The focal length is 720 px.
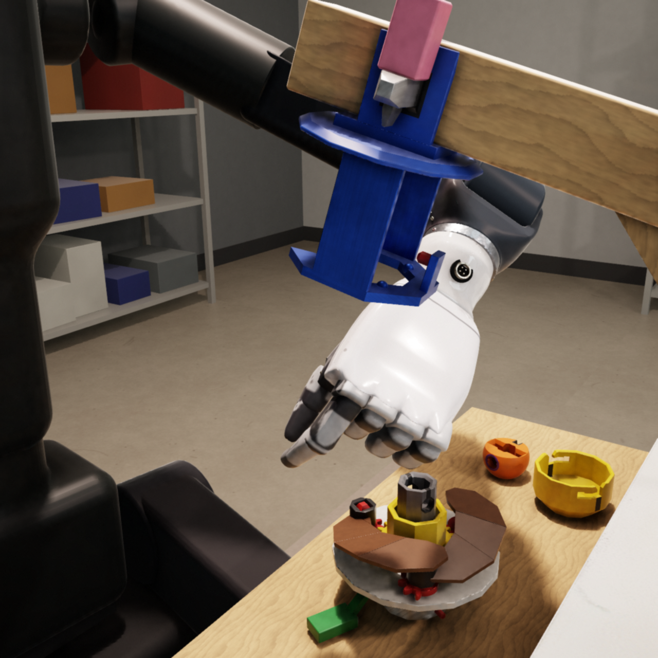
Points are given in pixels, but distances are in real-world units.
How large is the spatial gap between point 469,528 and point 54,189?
46.3 centimetres

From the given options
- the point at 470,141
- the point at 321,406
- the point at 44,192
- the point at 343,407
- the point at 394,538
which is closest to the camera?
the point at 470,141

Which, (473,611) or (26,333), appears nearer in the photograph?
(473,611)

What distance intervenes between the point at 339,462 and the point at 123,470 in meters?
0.629

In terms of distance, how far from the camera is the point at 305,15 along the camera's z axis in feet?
0.882

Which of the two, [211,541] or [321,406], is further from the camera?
[211,541]

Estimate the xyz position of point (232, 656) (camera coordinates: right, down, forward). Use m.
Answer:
(-0.070, 0.236, 0.522)

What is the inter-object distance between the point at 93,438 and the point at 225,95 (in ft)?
5.860

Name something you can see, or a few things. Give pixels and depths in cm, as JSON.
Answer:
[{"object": "bracket", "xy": [371, 169], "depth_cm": 25.9}, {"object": "orange rounded hub", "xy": [497, 461], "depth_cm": 73.4}, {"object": "bowl", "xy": [576, 496], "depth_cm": 66.0}, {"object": "blade", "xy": [485, 526], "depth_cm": 54.4}, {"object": "pink block-handled pin", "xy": [403, 38], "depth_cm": 23.8}]

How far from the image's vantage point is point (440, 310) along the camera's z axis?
44.8cm

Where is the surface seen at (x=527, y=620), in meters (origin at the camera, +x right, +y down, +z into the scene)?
(0.152, 0.223, 0.553)

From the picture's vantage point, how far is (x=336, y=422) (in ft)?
1.360

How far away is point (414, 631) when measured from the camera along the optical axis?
0.543 m

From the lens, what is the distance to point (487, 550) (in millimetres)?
524

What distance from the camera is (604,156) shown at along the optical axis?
0.241 m

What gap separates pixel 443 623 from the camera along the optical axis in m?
0.551

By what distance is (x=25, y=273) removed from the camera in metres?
0.668

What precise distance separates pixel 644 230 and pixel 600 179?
0.024 meters
